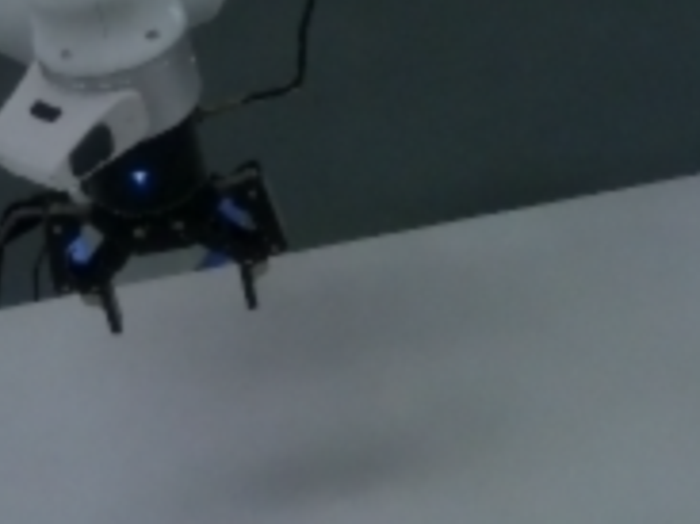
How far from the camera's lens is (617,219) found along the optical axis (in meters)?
1.484

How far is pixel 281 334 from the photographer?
137.4 centimetres

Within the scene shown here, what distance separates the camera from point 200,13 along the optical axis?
4.767 feet

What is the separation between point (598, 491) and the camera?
1207mm

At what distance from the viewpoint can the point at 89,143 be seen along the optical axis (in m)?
0.801

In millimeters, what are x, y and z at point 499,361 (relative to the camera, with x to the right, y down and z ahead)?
(136, 91, 1333)

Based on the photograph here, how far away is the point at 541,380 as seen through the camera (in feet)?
4.303

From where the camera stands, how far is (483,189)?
2.795 meters

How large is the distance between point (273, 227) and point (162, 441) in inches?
16.19

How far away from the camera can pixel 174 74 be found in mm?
823

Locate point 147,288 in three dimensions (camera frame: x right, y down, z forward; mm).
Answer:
(-202, 27, 1435)

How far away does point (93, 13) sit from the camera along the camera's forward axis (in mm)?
778

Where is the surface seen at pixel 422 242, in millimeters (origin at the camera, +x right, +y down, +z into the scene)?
(72, -18, 1471)

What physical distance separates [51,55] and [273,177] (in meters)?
2.052

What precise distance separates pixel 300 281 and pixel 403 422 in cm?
22.0
